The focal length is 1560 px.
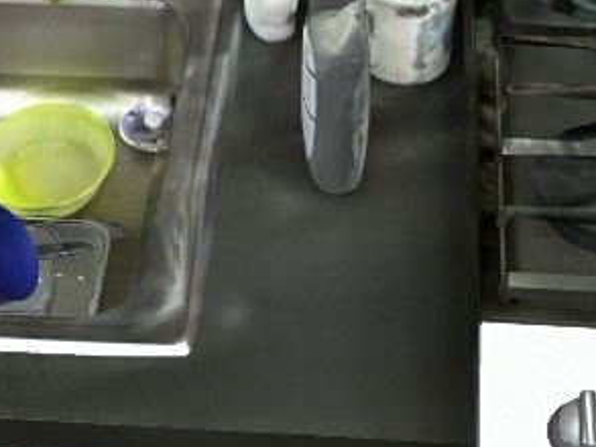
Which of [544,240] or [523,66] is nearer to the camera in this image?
[544,240]

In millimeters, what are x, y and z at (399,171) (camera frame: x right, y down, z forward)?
(77, -39, 1203)

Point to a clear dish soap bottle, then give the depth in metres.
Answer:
[348, 70], 1.098 metres

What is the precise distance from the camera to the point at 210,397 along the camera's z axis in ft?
3.447

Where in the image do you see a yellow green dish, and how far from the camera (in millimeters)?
(49,157), 1387 millimeters

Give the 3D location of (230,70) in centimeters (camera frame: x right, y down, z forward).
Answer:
(-5.5, -12.5, 128.1)

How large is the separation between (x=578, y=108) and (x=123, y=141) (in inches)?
17.29

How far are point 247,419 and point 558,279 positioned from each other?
0.222m

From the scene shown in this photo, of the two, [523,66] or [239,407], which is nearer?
[239,407]

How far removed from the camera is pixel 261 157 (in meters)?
1.215

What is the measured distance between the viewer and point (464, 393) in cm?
105.4

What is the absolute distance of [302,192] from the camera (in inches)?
46.78

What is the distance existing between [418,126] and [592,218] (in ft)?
0.784

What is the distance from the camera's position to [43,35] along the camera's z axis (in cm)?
138.7

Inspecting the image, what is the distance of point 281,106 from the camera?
1256 millimetres

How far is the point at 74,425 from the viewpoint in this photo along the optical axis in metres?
1.039

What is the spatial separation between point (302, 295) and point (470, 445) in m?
0.180

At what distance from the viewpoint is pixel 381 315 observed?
1.101 metres
